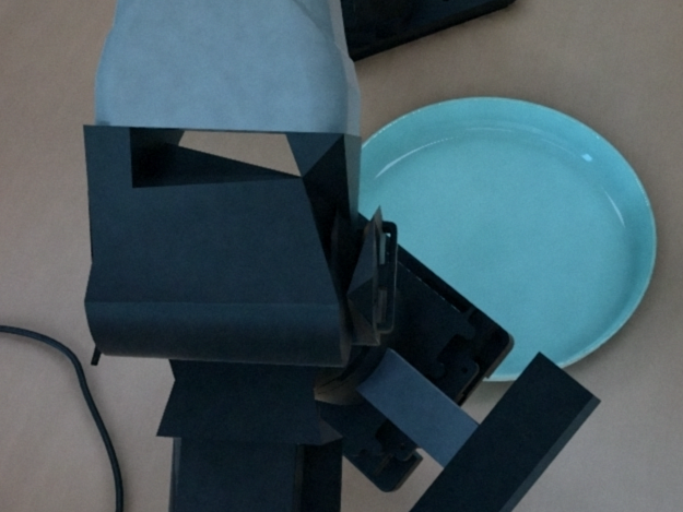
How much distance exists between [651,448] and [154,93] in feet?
1.22

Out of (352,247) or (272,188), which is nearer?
(272,188)

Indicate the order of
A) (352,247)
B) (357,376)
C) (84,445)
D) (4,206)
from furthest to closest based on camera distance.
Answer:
1. (4,206)
2. (84,445)
3. (357,376)
4. (352,247)

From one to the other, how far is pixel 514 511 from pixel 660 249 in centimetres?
17.7

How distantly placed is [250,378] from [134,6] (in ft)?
0.38

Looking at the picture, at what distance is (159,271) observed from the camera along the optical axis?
10.86 inches

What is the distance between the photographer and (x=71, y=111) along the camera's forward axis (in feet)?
2.23

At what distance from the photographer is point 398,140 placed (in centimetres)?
63.9

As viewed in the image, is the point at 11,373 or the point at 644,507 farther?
the point at 11,373

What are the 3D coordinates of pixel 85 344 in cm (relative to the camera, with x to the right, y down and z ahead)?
(-14.1, 4.9, 59.4)

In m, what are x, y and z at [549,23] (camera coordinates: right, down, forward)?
(0.135, -0.152, 0.693)

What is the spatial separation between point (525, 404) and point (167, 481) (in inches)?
9.31

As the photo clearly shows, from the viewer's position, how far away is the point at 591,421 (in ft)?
1.81

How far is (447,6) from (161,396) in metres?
0.31

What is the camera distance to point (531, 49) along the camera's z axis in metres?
0.68

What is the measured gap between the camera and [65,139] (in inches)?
26.29

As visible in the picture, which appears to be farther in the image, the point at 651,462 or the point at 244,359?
the point at 651,462

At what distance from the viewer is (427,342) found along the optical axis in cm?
43.2

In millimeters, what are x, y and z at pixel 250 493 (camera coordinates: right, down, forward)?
(-27, 70, 316)

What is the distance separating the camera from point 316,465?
340 millimetres

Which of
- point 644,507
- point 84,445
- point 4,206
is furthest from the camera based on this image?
point 4,206

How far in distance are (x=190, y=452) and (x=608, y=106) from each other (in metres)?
0.42

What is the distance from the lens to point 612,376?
1.852ft
